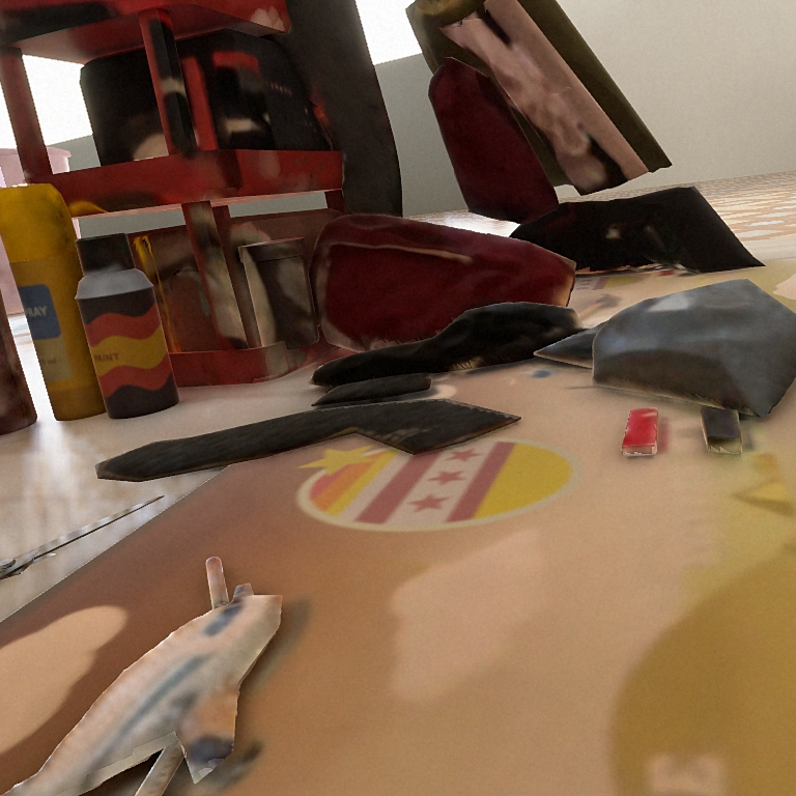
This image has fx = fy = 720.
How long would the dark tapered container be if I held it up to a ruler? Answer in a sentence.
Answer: The longest visible dimension of the dark tapered container is 11.0 cm.
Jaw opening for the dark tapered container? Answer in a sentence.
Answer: The width of the dark tapered container is 6.0 cm.
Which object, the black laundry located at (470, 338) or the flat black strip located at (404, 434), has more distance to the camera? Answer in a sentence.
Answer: Depth comparison of the black laundry located at (470, 338) and the flat black strip located at (404, 434): the farther is the black laundry.
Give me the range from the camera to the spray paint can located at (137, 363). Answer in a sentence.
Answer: The distance from the camera to the spray paint can located at (137, 363) is 64.8 cm.
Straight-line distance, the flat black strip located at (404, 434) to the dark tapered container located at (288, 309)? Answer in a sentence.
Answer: The vector from the flat black strip located at (404, 434) to the dark tapered container located at (288, 309) has a length of 30.3 cm.
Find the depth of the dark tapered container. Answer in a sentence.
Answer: Along the camera's viewing axis, the dark tapered container is 73.1 cm out.
